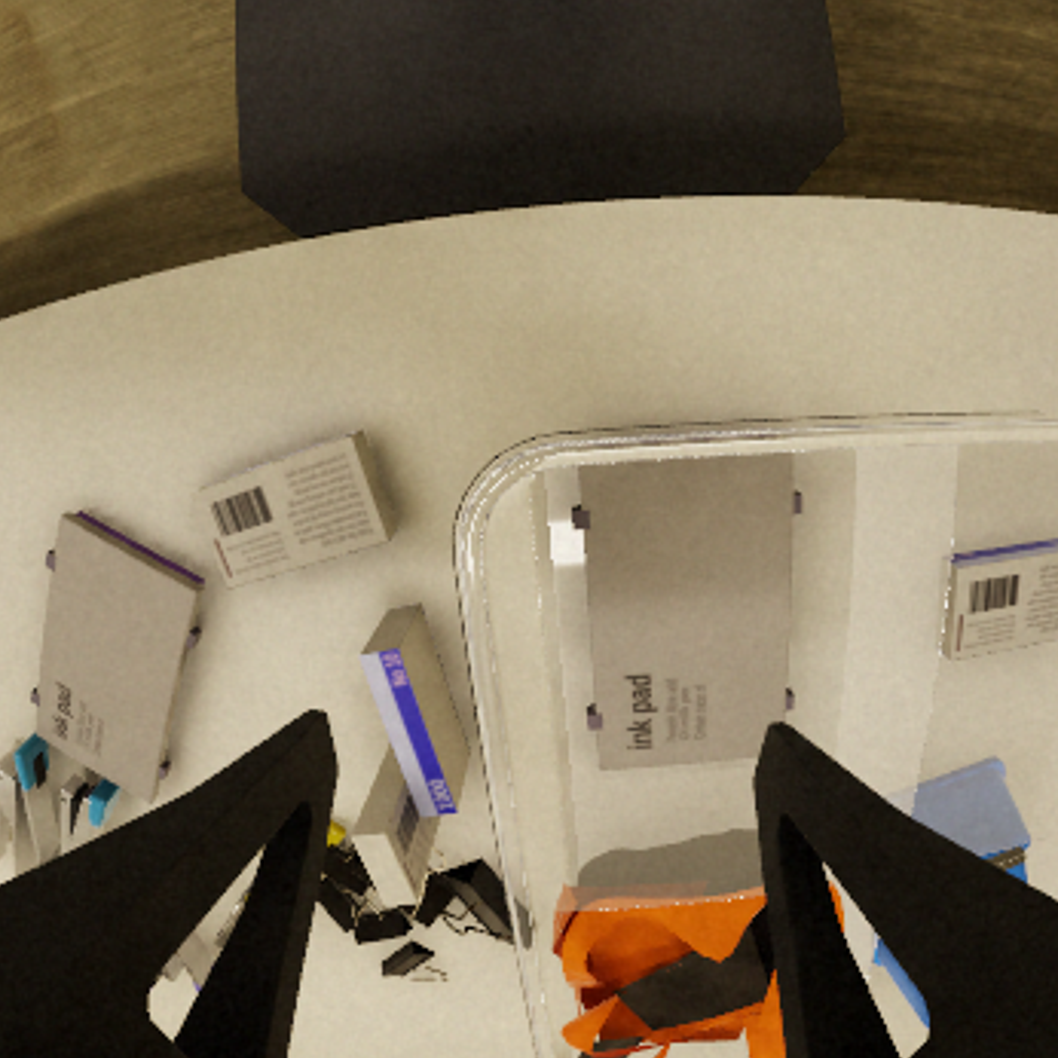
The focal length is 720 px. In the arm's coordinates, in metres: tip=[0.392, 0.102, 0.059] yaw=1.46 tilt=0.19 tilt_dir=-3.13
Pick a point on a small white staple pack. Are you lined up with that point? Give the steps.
Small white staple pack: at (389, 842)
Going straight down, the gripper lands at: (559, 564)
Gap right in the image ≈ -0.040 m
Gap up in the image ≈ -0.058 m
Image right, in the arm's axes = (cos(yaw), sin(yaw)) = (cos(1.46), sin(1.46)) = (0.111, 0.994)
Image up, in the arm's axes = (-sin(yaw), cos(yaw)) = (-0.994, 0.111)
Move = gap right × image right + gap up × image up = -0.040 × (0.111, 0.994) + (-0.058) × (-0.994, 0.111) = (0.053, -0.046) m
Goal = tip + move = (0.392, 0.102) + (0.053, -0.046) = (0.445, 0.056) m
Length of the move = √(0.053² + (-0.046)²) = 0.070 m
Lined up (within 0.02 m)? 0.070 ≥ 0.02, so no
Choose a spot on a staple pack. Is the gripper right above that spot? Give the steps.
Staple pack: at (1047, 579)
Going straight down, the gripper lands at: (559, 564)
Gap right in the image ≈ 0.150 m
Gap up in the image ≈ 0.004 m
Image right, in the arm's axes = (cos(yaw), sin(yaw)) = (cos(1.46), sin(1.46)) = (0.111, 0.994)
Image up, in the arm's axes = (-sin(yaw), cos(yaw)) = (-0.994, 0.111)
Move = gap right × image right + gap up × image up = 0.150 × (0.111, 0.994) + 0.004 × (-0.994, 0.111) = (0.013, 0.150) m
Goal = tip + move = (0.392, 0.102) + (0.013, 0.150) = (0.405, 0.252) m
Length of the move = √(0.013² + 0.150²) = 0.151 m
Lined up (within 0.02 m)? 0.151 ≥ 0.02, so no
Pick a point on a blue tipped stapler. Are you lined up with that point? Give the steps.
Blue tipped stapler: at (81, 814)
Going straight down, the gripper lands at: (559, 564)
Gap right in the image ≈ -0.177 m
Gap up in the image ≈ -0.103 m
Image right, in the arm's axes = (cos(yaw), sin(yaw)) = (cos(1.46), sin(1.46)) = (0.111, 0.994)
Image up, in the arm's axes = (-sin(yaw), cos(yaw)) = (-0.994, 0.111)
Move = gap right × image right + gap up × image up = -0.177 × (0.111, 0.994) + (-0.103) × (-0.994, 0.111) = (0.083, -0.187) m
Goal = tip + move = (0.392, 0.102) + (0.083, -0.187) = (0.475, -0.085) m
Length of the move = √(0.083² + (-0.187)²) = 0.205 m
Lined up (within 0.02 m)? 0.205 ≥ 0.02, so no
